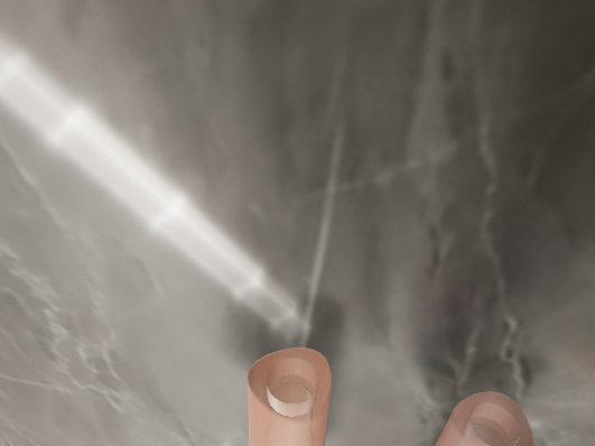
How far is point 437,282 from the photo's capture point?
85 millimetres

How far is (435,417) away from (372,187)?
61mm

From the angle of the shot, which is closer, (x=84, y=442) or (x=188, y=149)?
(x=188, y=149)

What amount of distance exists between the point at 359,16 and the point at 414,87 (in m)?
0.012

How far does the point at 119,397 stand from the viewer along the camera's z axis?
108mm

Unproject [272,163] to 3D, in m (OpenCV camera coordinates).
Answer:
(-0.004, -0.009, 0.071)

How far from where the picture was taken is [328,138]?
0.069 metres

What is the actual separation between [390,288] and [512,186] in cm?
2.6

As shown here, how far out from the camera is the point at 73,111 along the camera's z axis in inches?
2.64

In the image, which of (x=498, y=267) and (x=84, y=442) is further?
(x=84, y=442)

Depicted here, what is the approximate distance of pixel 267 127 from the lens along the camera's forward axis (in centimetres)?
6.8

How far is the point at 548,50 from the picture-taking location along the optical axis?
61 millimetres

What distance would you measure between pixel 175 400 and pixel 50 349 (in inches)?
1.09

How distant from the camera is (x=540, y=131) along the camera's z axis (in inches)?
2.64

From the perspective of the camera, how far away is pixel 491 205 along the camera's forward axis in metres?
0.075

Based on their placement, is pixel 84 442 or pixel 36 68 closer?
pixel 36 68

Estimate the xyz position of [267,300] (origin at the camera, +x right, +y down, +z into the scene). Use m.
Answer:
(-0.005, 0.014, 0.089)

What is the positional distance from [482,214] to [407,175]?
14mm

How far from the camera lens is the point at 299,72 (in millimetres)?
63

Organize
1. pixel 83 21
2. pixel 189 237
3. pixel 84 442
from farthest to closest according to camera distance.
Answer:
pixel 84 442 > pixel 189 237 > pixel 83 21

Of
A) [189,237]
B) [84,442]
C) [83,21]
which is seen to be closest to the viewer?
[83,21]

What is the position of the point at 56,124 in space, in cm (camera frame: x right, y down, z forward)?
(-3.3, -1.4, 6.8)
